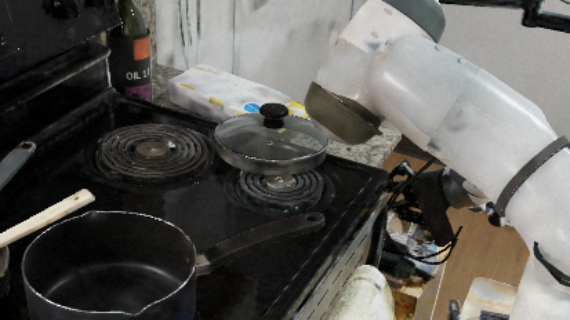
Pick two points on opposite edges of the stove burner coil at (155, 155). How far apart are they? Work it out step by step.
Actual size ~ 18.1 cm
Endpoints: (99, 155), (207, 155)
Size in pixels = 207 - 99 = 108 px
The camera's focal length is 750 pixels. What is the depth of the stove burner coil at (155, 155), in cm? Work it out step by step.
Distance = focal length * actual size / size in pixels = 750 * 18.1 / 108 = 125.7 cm
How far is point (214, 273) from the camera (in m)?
1.077
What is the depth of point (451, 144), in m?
0.826
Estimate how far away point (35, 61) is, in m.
1.225
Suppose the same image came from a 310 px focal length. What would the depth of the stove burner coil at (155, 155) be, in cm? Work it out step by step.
Distance = focal length * actual size / size in pixels = 310 * 18.1 / 108 = 52.0 cm
